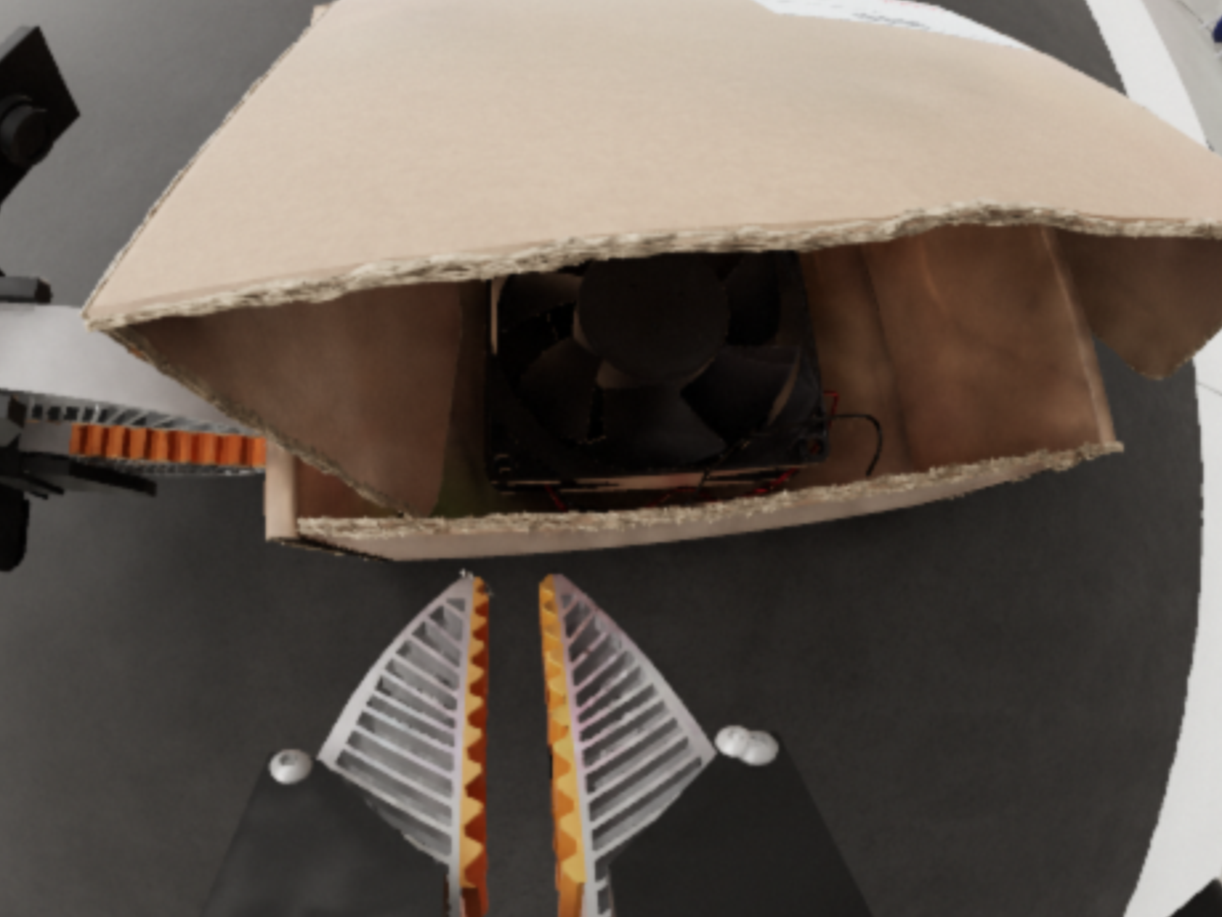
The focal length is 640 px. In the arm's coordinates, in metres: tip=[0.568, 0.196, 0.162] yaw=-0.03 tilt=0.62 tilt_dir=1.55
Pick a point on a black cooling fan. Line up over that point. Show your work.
Black cooling fan: pixel (668, 306)
Going straight down, the gripper lands at: (525, 601)
Offset right in the picture ≈ 0.043 m
Offset up in the picture ≈ 0.075 m
Picture right, in the arm's axes = (cos(yaw), sin(yaw)) = (cos(-0.03), sin(-0.03)) = (1.000, -0.030)
Picture up, in the arm's axes = (-sin(yaw), cos(yaw)) = (0.030, 1.000)
Move = offset right × picture right + offset up × picture up = 0.043 × (1.000, -0.030) + 0.075 × (0.030, 1.000) = (0.045, 0.074) m
New position = tip + move = (0.568, 0.196) + (0.045, 0.074) = (0.613, 0.270) m
Distance to move = √(0.045² + 0.074²) = 0.087 m
Already lined up (within 0.02 m)? 0.087 ≥ 0.02, so no
